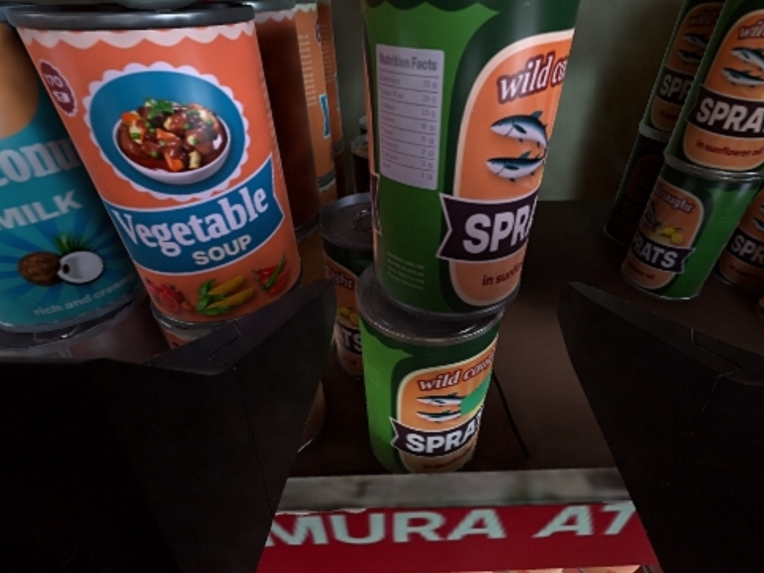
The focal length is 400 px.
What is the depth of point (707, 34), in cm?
24.1
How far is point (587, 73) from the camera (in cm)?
33.5
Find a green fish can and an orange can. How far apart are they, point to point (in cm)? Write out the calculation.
Green fish can: pixel (448, 254), depth ≈ 11.1 cm
Orange can: pixel (157, 79), depth ≈ 8.8 cm
Difference in the image plane ≈ 7.6 cm
Depth difference = 11.1 - 8.8 = 2.3 cm
Distance = sqrt(difference in the image plane^2 + depth difference^2) = sqrt(7.6^2 + 2.3^2) = 7.9 cm
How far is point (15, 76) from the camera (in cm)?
9.9
